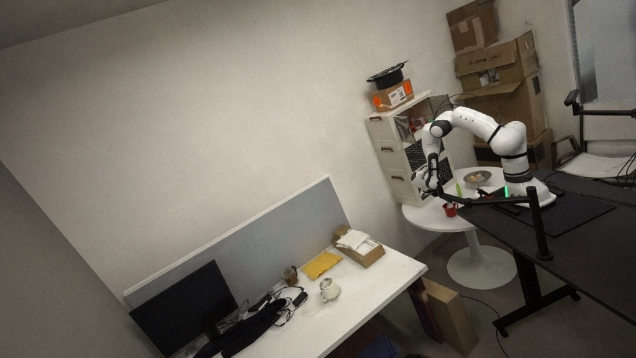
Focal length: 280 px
| nearer of the monitor at pixel 177,304 and the open carton at pixel 512,71 | The monitor |
| pixel 185,308 depth value | 1.72 meters |
| pixel 418,327 range from camera | 2.16 meters |
| distance from camera to pixel 379,126 | 2.17 meters |
| pixel 418,73/pixel 190,153 farther from lens | Pixel 418,73 |
| pixel 492,281 distance from lens | 2.23 meters |
| the open carton at pixel 512,71 → pixel 185,308 length | 3.01 meters |
